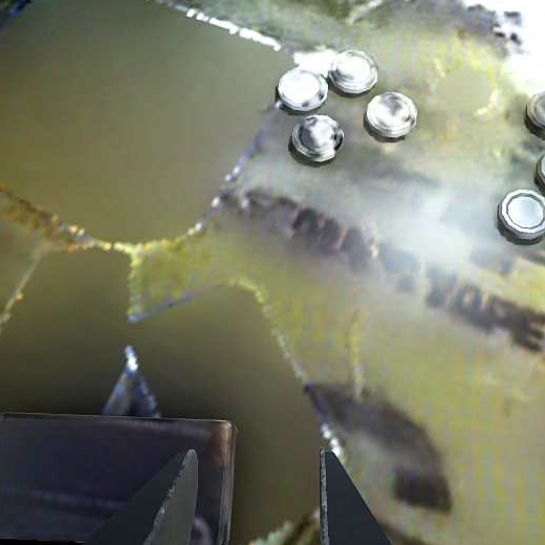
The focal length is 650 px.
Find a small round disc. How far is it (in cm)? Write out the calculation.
Pixel: (525, 223)
Endpoints: (510, 234), (538, 192)
Span in the image = √((538 − 510)² + (234 − 192)²) = 50 px
Real span ≈ 1.0 cm
Distance from the camera = focal length × real span / span in the image = 650 × 1.0 / 50 = 13.0 cm
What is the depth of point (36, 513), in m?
0.098
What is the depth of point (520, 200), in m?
0.125
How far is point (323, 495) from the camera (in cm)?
6.6
